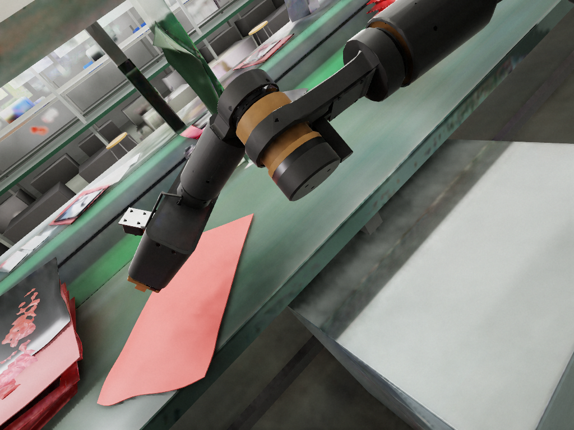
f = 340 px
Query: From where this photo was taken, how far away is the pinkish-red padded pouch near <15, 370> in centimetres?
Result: 48.6
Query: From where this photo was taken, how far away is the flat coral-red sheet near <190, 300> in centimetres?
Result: 48.8
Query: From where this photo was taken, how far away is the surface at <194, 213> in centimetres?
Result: 34.5
